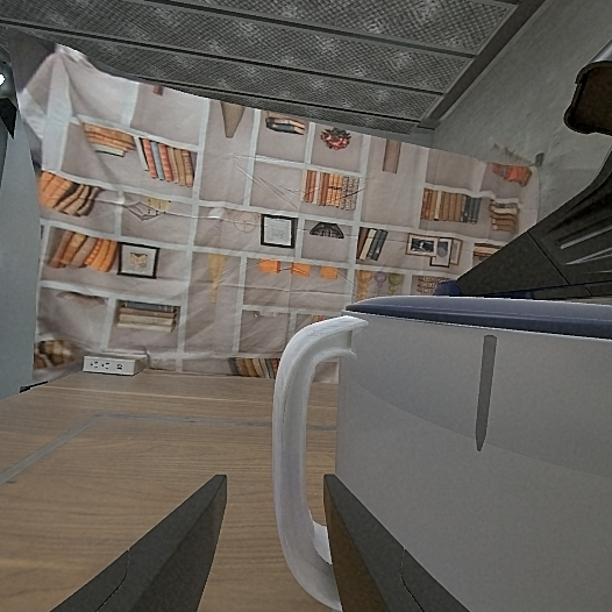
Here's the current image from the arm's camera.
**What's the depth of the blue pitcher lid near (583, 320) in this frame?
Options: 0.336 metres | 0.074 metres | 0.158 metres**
0.074 metres

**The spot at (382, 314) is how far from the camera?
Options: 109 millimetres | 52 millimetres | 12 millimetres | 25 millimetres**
109 millimetres

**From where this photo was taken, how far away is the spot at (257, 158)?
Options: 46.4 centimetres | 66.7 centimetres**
66.7 centimetres

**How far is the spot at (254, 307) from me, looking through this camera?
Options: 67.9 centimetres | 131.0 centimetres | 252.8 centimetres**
67.9 centimetres

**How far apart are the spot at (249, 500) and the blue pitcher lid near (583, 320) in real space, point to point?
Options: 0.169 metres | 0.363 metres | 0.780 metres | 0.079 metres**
0.363 metres

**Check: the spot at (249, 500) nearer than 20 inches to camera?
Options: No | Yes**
Yes

